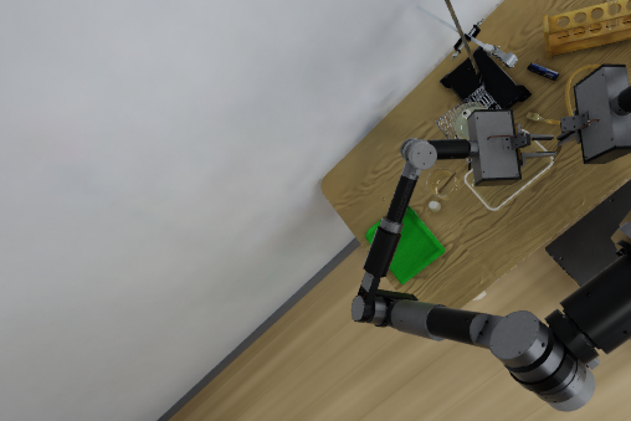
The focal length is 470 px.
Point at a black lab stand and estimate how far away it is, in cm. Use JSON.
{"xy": [475, 75], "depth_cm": 133.2}
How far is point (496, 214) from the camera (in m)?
1.284
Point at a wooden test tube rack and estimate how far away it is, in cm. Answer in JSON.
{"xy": [571, 32], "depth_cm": 119.6}
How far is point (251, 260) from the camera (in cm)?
172.3
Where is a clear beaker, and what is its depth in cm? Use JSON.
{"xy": [441, 190], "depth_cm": 131.7}
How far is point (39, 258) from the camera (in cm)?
107.5
